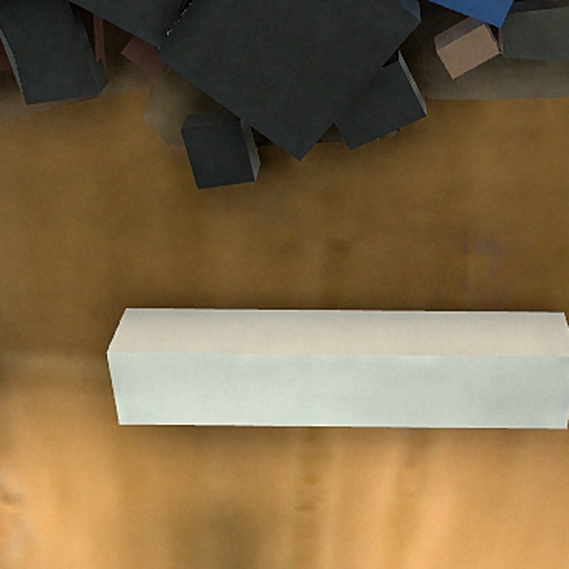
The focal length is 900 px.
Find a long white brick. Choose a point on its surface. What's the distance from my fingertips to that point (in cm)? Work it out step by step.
Where the fingertips would meet: at (311, 352), depth ≈ 9.2 cm
Long white brick: at (393, 391), depth ≈ 9.6 cm
Ahead = object depth - fingertip depth = 9.6 - 9.2 = 0.4 cm
Right of the fingertips ≈ 0.8 cm
Down from the fingertips ≈ 0.5 cm
Straight-line distance = √(ahead² + right² + down²) = √(0.4² + 0.8² + 0.5²) = 1.0 cm
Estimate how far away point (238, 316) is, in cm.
9.9
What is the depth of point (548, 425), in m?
0.098
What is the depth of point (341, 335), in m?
0.096
